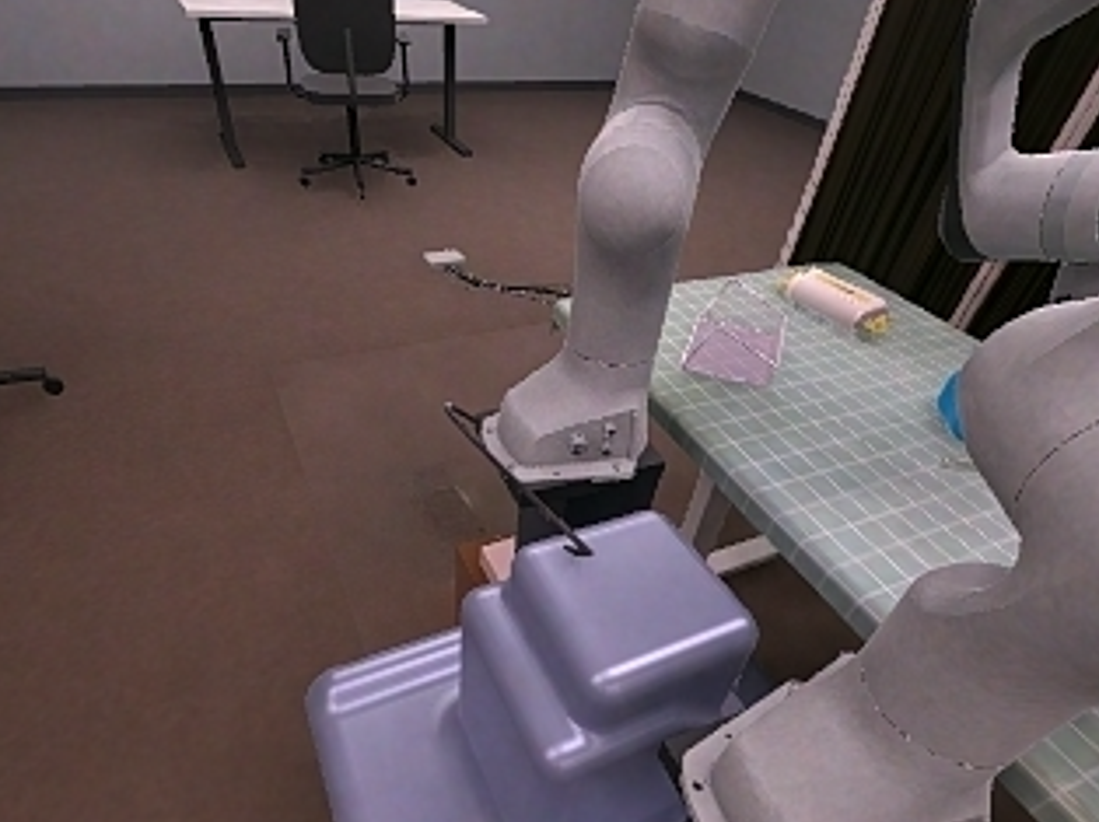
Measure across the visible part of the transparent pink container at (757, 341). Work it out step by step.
True size ≈ 15.4 cm
Edge pixels: (696, 320), (779, 347)
Size in pixels = sqrt((779 - 696)^2 + (347 - 320)^2) = 87 px
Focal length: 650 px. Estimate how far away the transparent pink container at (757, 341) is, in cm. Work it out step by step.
Distance from the camera = focal length * true size / size in pixels = 650 * 15.4 / 87 = 115.1 cm
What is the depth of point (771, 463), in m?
0.889
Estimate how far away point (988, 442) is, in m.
0.358
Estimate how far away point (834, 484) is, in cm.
86.6
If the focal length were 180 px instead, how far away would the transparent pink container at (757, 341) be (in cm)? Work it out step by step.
Distance from the camera = focal length * true size / size in pixels = 180 * 15.4 / 87 = 31.9 cm
